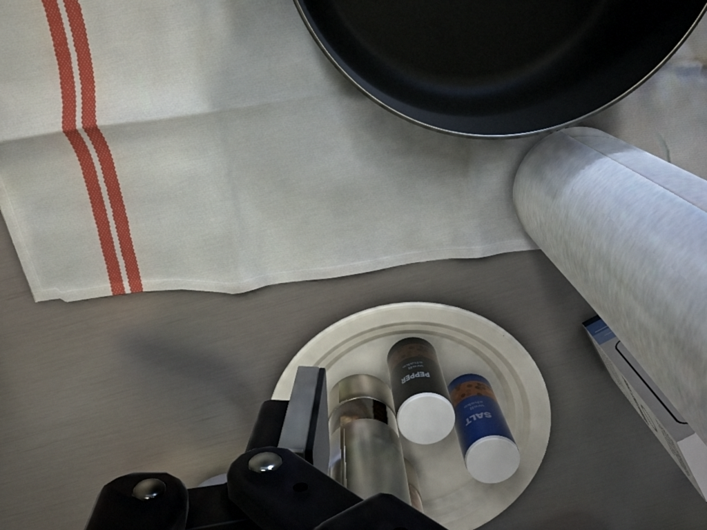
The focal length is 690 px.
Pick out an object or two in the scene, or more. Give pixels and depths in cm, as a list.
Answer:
- dark spice shaker (418, 364): 50.0 cm
- blue spice shaker (494, 442): 47.4 cm

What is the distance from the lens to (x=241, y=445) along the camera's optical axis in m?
0.58

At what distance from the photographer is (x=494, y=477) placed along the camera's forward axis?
48.5 centimetres

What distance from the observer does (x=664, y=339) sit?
10.84 inches

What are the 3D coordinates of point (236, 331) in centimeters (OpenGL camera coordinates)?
(-9.1, -5.2, -54.1)

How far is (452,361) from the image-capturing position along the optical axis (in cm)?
55.2

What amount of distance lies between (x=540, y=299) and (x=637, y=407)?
10.5cm

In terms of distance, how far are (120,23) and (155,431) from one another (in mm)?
318

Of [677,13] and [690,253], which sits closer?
[690,253]

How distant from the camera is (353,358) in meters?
0.55

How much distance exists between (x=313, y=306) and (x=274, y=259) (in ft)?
0.16

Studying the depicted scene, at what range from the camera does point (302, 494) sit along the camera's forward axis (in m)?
0.10

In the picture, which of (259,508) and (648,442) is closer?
(259,508)

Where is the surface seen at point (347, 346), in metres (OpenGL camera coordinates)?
(-0.005, -0.063, -0.537)

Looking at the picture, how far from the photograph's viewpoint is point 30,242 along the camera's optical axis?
0.51m

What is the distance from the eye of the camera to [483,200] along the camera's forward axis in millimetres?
507

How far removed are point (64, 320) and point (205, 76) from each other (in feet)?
0.72

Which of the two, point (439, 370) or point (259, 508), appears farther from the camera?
point (439, 370)
